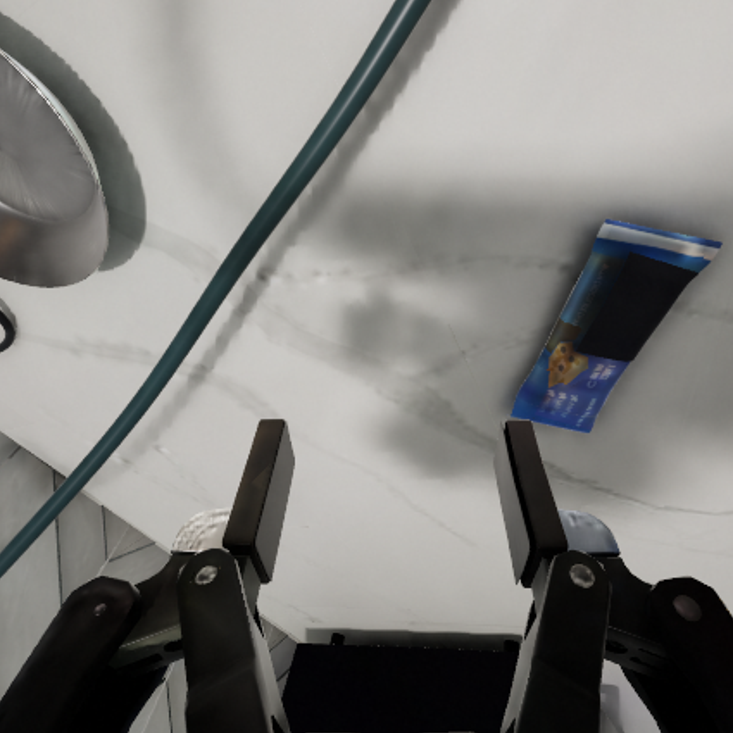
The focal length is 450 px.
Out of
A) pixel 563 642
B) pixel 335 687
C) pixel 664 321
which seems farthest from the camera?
pixel 335 687

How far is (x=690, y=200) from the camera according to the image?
17.5 centimetres

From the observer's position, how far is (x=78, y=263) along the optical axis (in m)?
0.247

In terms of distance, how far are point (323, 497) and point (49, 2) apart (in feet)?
1.189

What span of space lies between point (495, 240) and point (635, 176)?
61 mm

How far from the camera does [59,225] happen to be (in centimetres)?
25.7

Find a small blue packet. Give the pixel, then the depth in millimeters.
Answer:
(613, 326), 209 millimeters

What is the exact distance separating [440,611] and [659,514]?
0.312 metres

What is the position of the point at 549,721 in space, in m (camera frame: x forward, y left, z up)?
(0.072, -0.028, -0.054)

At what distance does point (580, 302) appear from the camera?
0.673 feet

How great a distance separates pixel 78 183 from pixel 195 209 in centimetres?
6.2

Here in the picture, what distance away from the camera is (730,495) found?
0.973ft

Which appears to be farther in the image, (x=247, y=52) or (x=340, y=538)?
(x=340, y=538)

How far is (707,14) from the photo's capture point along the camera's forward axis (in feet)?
0.441

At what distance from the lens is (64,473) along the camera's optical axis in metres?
0.494

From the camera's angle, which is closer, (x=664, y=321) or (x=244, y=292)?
(x=664, y=321)

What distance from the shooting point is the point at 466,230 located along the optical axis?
0.677 ft

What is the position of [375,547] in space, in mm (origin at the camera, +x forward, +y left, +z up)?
(466, -10, -179)
